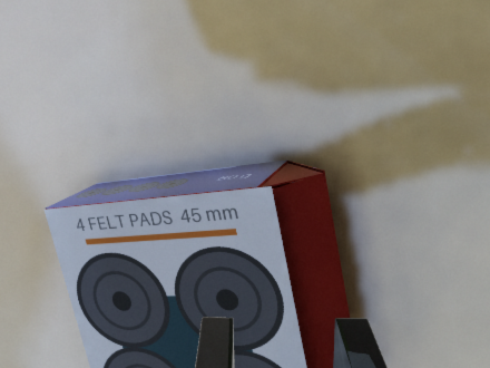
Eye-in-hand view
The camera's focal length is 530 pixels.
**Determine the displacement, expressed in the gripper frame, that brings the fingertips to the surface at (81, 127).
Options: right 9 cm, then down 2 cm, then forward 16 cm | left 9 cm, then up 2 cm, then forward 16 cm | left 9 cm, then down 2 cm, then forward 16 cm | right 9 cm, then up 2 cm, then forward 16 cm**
left 9 cm, then up 2 cm, then forward 16 cm

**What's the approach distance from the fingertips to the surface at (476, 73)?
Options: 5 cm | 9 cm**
9 cm

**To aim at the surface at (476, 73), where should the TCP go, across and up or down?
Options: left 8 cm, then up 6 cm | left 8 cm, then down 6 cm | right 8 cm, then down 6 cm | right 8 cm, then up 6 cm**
right 8 cm, then up 6 cm

